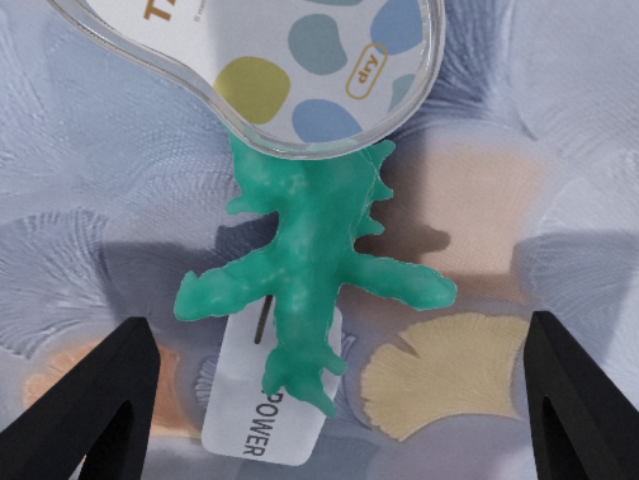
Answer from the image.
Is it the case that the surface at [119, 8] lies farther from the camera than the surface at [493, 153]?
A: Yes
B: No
B
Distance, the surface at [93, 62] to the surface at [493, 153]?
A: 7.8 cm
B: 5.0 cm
A
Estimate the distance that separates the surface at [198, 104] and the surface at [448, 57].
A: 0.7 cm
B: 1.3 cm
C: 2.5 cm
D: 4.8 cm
D
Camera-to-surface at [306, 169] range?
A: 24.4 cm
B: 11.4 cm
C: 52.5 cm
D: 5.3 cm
B
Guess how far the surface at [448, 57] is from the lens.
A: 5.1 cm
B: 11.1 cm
B
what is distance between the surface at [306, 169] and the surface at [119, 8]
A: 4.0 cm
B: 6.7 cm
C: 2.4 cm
A
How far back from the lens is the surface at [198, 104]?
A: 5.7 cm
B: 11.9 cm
B
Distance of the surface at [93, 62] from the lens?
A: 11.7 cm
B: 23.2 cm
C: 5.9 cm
A
